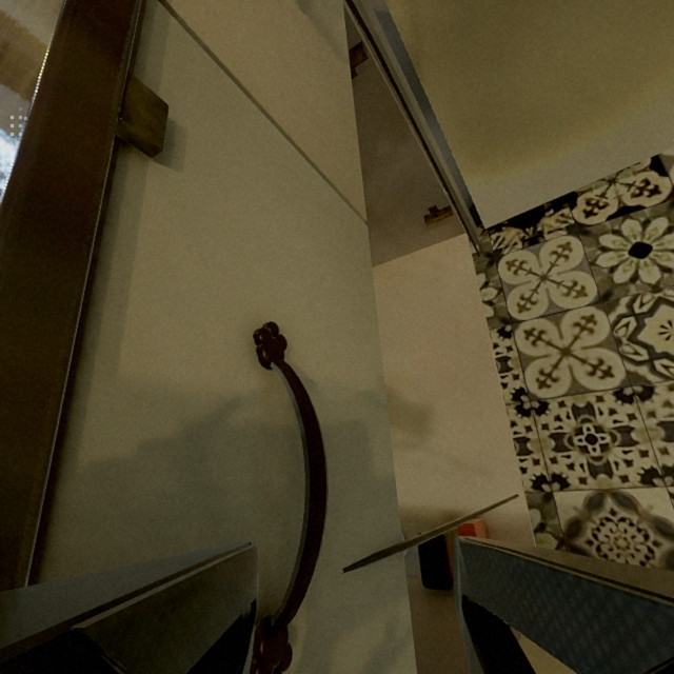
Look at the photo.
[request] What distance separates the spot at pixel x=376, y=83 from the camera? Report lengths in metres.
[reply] Somewhere near 0.614 metres.
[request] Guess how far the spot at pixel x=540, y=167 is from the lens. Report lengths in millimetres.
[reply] 827 millimetres.
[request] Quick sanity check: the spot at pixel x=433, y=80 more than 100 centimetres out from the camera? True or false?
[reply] False
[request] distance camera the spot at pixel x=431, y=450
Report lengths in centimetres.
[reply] The spot at pixel x=431, y=450 sits about 90.2 centimetres away.
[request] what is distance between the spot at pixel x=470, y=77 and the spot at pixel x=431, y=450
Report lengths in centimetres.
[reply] Just about 74.5 centimetres.
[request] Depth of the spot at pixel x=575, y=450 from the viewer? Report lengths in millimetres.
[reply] Around 839 millimetres.
